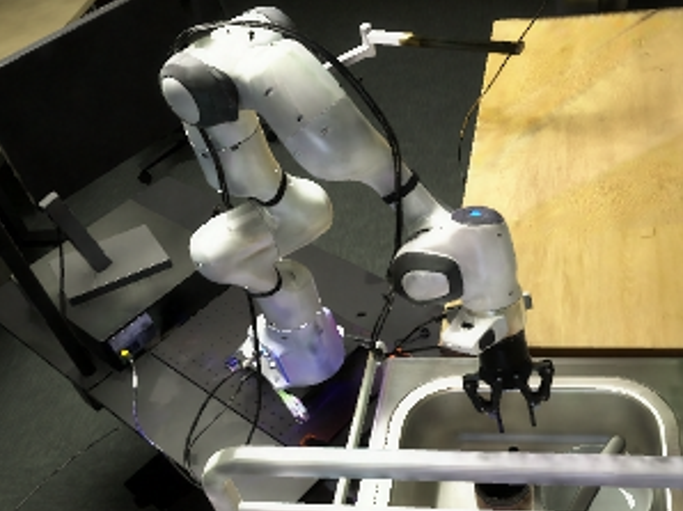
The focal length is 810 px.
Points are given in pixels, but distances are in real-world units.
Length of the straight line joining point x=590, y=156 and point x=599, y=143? ~0.06 m
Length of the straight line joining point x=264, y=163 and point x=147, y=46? ~0.66 m
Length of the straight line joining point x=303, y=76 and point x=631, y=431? ~0.78 m
